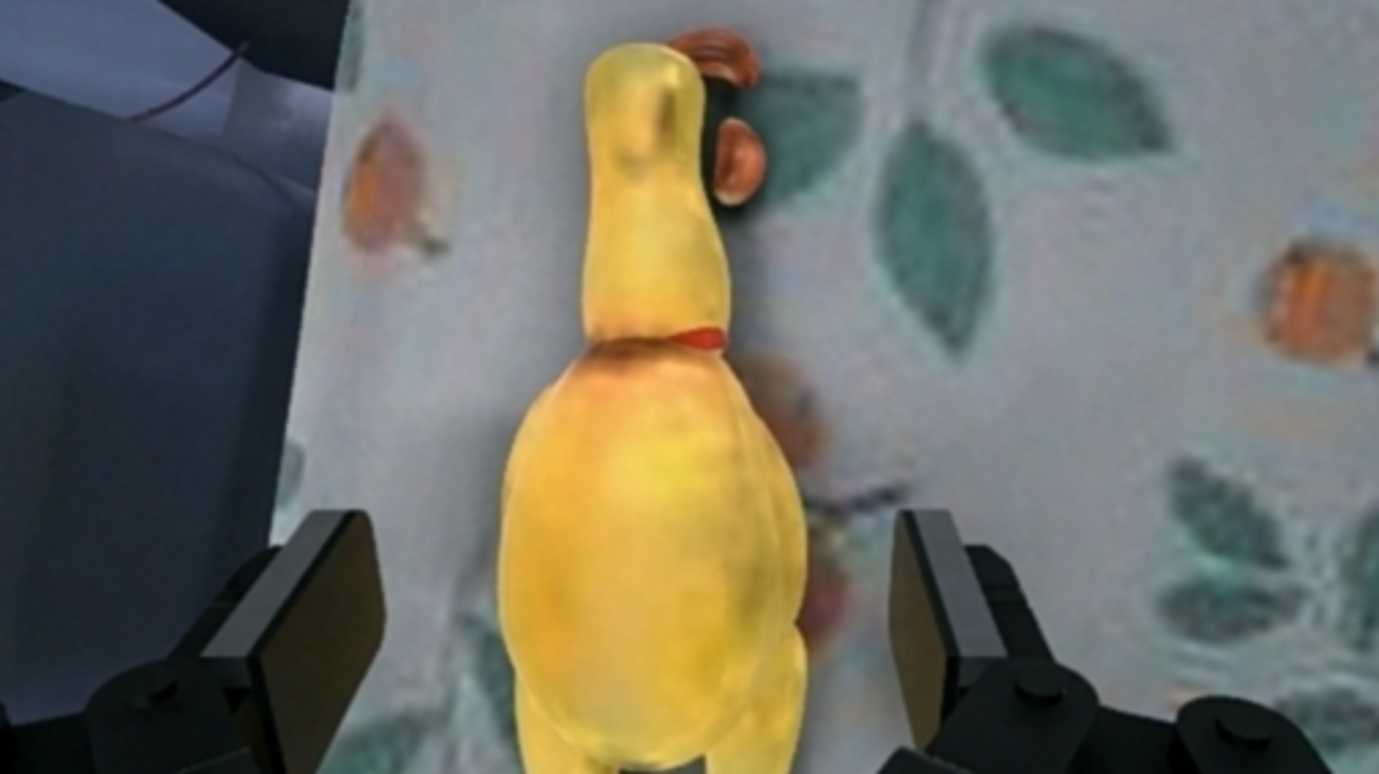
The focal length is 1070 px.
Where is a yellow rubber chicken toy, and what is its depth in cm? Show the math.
Pixel: (674, 508)
Edge pixels: (652, 43), (652, 771)
Size in pixels = 771 − 43 = 728 px
Actual size ≈ 10.8 cm
Depth = focal length × actual size ÷ size in pixels = 1070 × 10.8 ÷ 728 = 15.9 cm
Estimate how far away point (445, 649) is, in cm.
18.7
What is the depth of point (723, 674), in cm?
15.3
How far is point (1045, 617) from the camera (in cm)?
18.5
